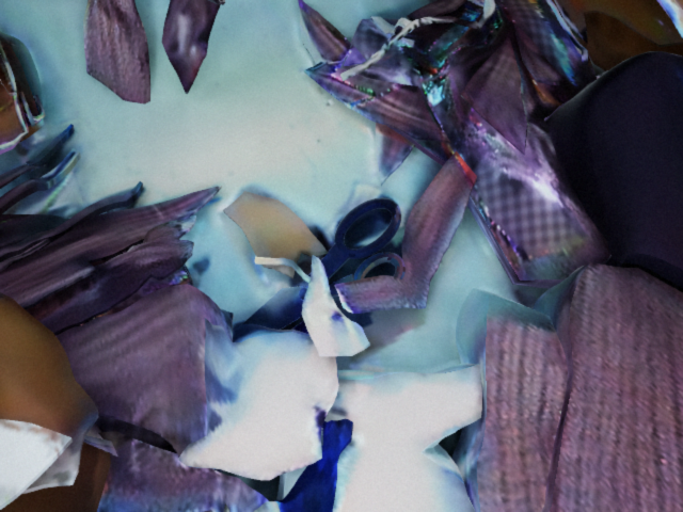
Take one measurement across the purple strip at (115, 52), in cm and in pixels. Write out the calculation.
Actual span: about 6.1 cm
Endpoints: (85, 54), (148, 50)
Span in pixels = sqrt((148 - 85)^2 + (54 - 50)^2) = 63 px
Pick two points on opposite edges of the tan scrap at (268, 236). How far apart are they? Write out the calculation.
Actual span: about 5.3 cm
Endpoints: (252, 250), (295, 214)
Span in pixels = sqrt((295 - 252)^2 + (250 - 214)^2) = 56 px
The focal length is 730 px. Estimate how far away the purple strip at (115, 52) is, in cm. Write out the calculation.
Distance = focal length * actual span / span in pixels = 730 * 6.1 / 63 = 70.7 cm
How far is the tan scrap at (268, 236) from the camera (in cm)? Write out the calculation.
Distance = focal length * actual span / span in pixels = 730 * 5.3 / 56 = 69.1 cm
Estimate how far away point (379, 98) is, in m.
0.712
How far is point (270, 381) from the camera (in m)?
0.619
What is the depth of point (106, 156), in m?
0.693
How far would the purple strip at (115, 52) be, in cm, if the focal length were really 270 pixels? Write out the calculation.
Distance = focal length * actual span / span in pixels = 270 * 6.1 / 63 = 26.1 cm
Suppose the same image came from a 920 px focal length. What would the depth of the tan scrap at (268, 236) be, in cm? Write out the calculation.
Distance = focal length * actual span / span in pixels = 920 * 5.3 / 56 = 87.1 cm
